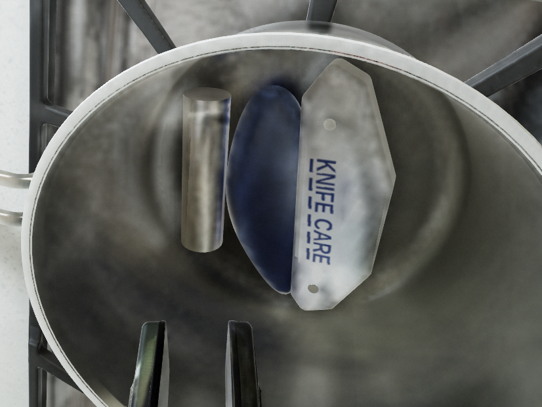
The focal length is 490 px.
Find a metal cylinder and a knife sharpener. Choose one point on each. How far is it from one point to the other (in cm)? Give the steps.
Metal cylinder: at (208, 200), depth ≈ 23.6 cm
Knife sharpener: at (292, 224), depth ≈ 23.3 cm
Difference across the image ≈ 4.1 cm
Depth difference = 23.6 - 23.3 = 0.3 cm
Distance = sqrt(difference across the image^2 + depth difference^2) = sqrt(4.1^2 + 0.3^2) = 4.1 cm
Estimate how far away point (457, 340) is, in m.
0.192
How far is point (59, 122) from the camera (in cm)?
26.7
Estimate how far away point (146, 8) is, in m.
0.234
